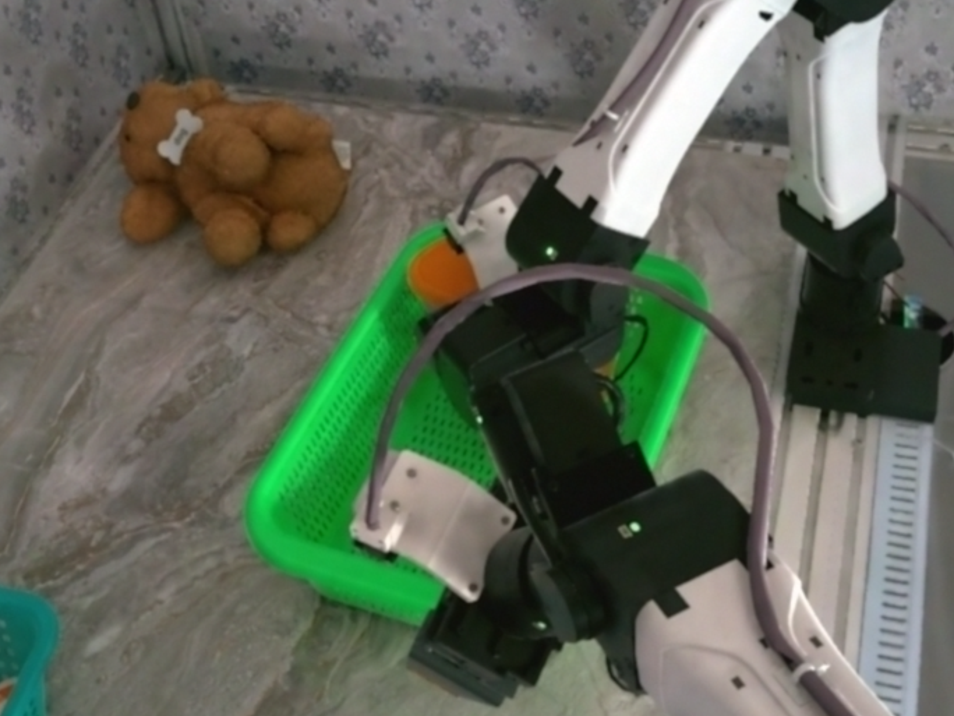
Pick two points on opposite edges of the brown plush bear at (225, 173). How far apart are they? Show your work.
Physical span ≈ 23.3 cm
Edges: (118, 144), (342, 206)
Span in pixels = √((342 − 118)² + (206 − 144)²) = 232 px
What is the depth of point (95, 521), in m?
1.033
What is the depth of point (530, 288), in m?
0.879
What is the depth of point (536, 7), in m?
1.346
